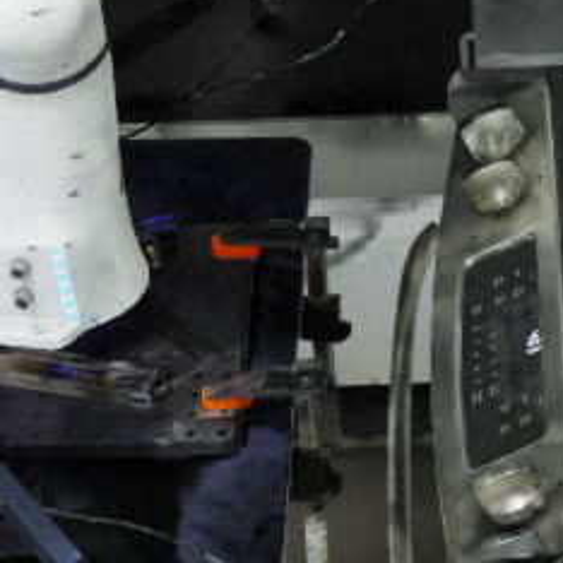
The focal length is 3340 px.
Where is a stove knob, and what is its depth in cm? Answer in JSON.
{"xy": [489, 188], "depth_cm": 296.9}
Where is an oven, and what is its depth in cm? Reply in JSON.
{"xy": [419, 251], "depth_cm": 315.7}
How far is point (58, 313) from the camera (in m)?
2.755
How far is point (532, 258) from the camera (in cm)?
290.3
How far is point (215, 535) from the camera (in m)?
2.637
